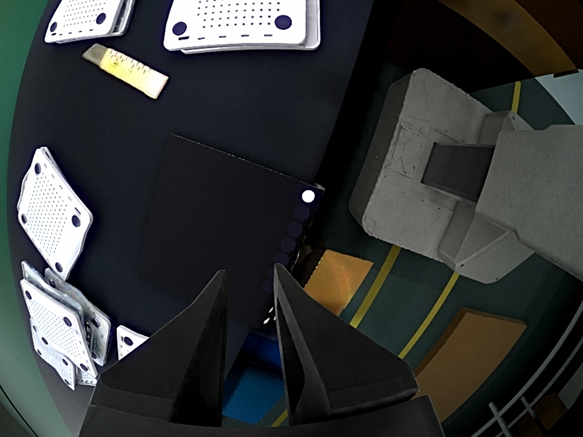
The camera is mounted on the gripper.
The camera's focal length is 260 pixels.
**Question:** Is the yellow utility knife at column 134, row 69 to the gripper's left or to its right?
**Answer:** left

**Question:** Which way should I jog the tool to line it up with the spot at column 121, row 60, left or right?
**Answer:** left

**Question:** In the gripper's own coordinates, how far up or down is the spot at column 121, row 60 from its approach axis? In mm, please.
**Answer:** up by 107

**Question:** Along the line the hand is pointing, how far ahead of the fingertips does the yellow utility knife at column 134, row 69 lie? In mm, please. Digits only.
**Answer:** 117

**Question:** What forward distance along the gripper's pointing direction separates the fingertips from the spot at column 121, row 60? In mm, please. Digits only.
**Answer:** 122

